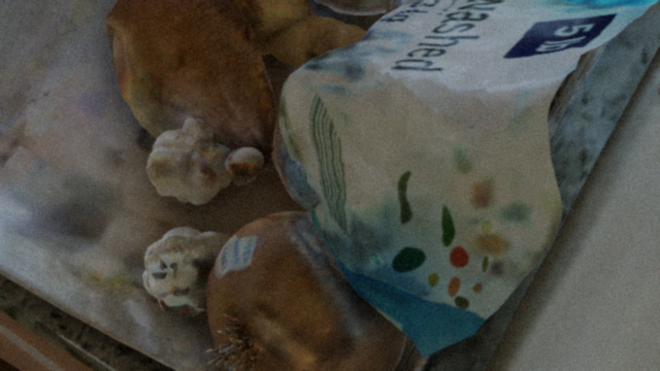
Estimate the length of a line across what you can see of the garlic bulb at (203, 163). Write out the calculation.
Physical size ≈ 3.4 cm
Edge pixels: (182, 126), (219, 190)
Size in pixels = √((219 - 182)² + (190 - 126)²) = 74 px
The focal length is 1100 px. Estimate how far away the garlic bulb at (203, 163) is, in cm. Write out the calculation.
Depth = focal length · physical size / size in pixels = 1100 · 3.4 / 74 = 50.5 cm
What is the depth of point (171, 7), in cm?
52.0
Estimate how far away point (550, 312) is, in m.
0.391
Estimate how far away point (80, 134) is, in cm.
55.4
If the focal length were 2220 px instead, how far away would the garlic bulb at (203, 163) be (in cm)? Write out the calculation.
Depth = focal length · physical size / size in pixels = 2220 · 3.4 / 74 = 102.0 cm
